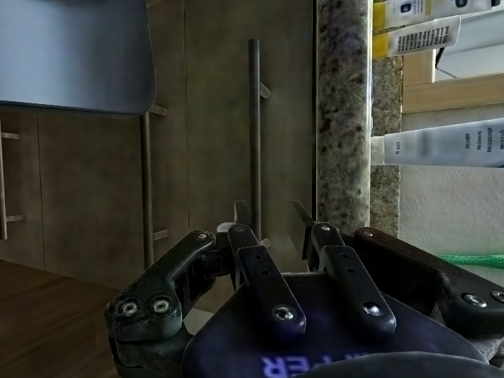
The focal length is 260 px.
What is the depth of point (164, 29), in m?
0.296
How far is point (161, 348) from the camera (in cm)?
7.8
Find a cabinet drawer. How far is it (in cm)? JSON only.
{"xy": [7, 204], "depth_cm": 47.8}
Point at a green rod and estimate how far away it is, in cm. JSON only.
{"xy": [493, 260], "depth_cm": 54.5}
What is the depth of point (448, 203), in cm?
60.7
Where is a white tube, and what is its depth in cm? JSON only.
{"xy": [415, 36], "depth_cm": 39.4}
